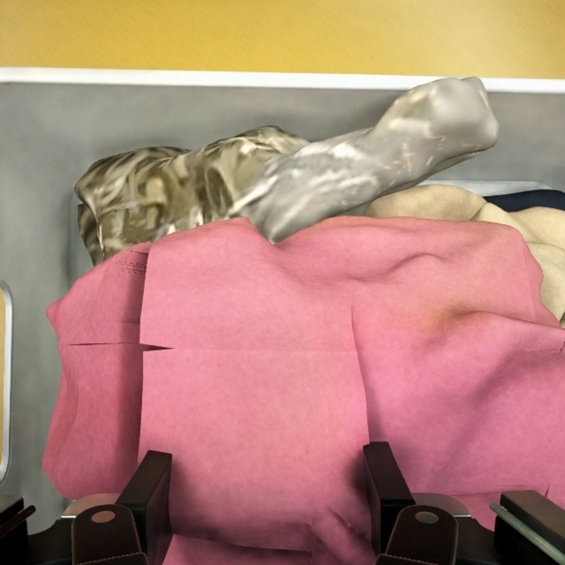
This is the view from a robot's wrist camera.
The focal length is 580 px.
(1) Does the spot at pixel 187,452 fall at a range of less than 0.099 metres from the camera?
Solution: No
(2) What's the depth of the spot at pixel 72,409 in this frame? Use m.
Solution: Maybe 0.16 metres.
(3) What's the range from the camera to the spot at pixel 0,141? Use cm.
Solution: 29 centimetres.
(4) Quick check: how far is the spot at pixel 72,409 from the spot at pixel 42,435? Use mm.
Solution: My estimate is 221 millimetres.
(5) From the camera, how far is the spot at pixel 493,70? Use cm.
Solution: The camera is 44 centimetres from the spot at pixel 493,70.
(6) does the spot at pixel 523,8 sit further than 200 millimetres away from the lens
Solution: Yes
